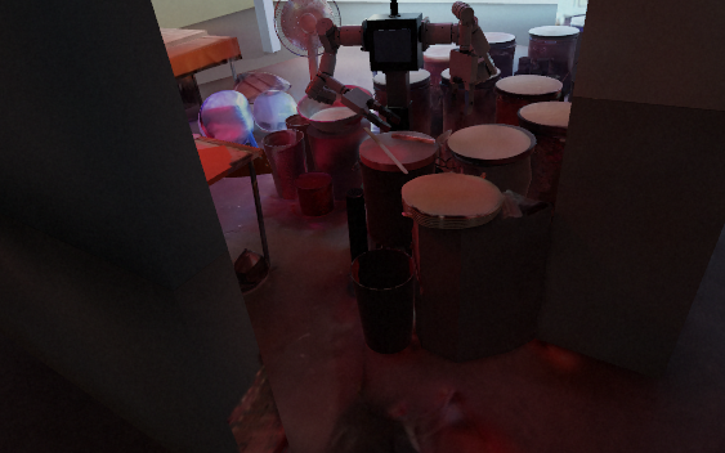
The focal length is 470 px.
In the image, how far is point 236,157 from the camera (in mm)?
2412

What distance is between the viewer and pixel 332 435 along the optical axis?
6.377ft

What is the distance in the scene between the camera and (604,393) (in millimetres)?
1989

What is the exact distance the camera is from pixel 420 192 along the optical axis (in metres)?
1.909

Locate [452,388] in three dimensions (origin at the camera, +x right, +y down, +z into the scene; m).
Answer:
(0.396, 0.709, 2.076)

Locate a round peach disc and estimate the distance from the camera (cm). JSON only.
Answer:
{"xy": [446, 193], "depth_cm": 189.3}

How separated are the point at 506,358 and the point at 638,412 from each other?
1.803ft

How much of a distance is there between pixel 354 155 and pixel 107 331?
2130 millimetres

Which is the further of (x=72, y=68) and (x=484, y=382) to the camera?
(x=484, y=382)

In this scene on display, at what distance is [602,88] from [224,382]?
1.495 metres

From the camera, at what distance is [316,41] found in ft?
11.466

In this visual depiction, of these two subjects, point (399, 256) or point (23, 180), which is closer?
point (23, 180)

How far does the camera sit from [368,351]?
90.66 inches

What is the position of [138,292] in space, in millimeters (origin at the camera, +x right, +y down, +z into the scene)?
(-573, 169, 1223)

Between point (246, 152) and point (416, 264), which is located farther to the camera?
point (246, 152)

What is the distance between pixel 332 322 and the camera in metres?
2.487

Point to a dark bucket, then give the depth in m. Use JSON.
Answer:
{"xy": [377, 283], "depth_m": 2.359}

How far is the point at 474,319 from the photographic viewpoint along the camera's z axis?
2.053 meters

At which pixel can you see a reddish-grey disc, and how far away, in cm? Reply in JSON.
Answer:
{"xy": [421, 152], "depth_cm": 225.1}

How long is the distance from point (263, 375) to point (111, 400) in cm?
101.8
